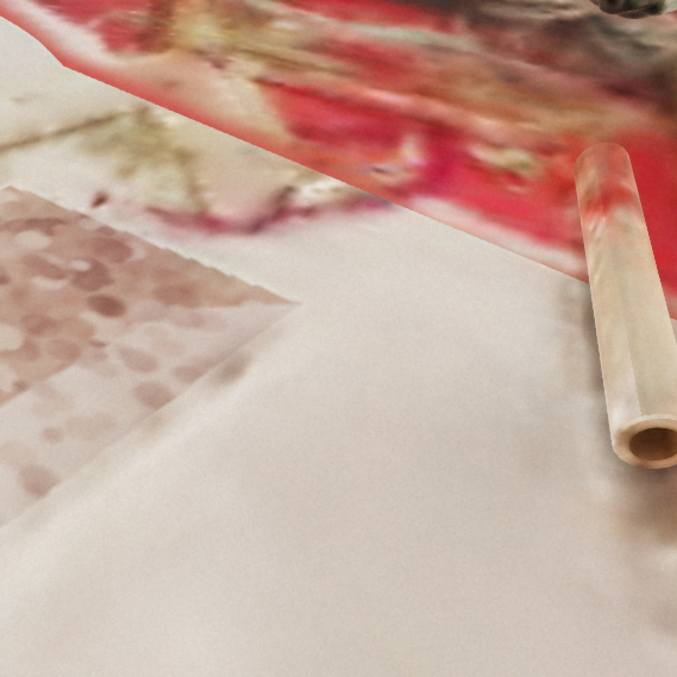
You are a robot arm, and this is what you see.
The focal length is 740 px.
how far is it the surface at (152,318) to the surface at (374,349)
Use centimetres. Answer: About 4.4 cm
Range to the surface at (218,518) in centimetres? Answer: About 11.5 cm
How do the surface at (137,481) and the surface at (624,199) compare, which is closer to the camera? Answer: The surface at (137,481)
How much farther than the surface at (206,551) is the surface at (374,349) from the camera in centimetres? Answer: About 3.0 cm
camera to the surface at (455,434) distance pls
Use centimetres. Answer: About 12.8 cm
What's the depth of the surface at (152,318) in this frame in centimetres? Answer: About 14.5 cm
